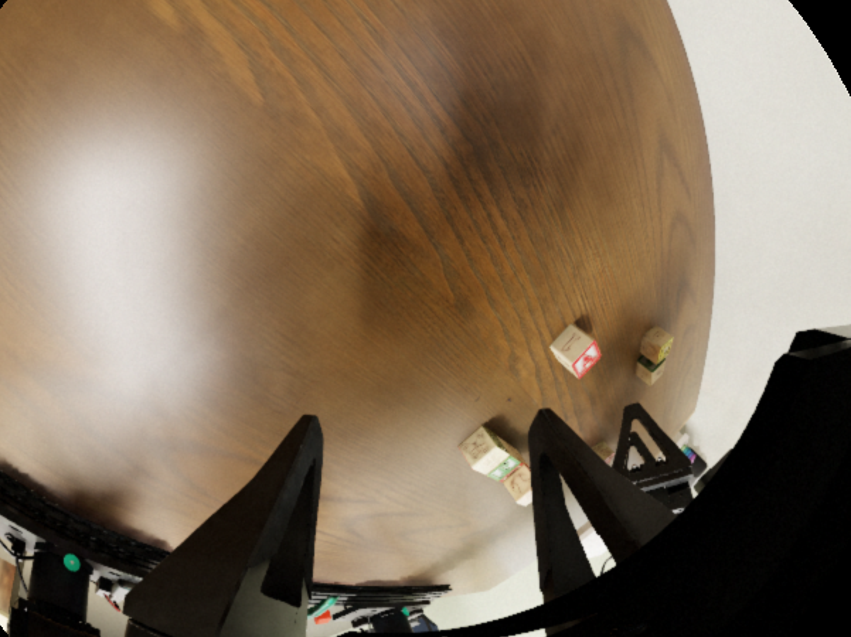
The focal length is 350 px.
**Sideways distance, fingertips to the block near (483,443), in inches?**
right 2.6

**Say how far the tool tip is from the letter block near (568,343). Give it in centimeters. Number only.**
20.8

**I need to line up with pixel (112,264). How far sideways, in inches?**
left 6.2

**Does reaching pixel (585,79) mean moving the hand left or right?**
right

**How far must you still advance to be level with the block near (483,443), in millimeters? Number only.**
94

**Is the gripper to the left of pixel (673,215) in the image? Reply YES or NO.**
YES

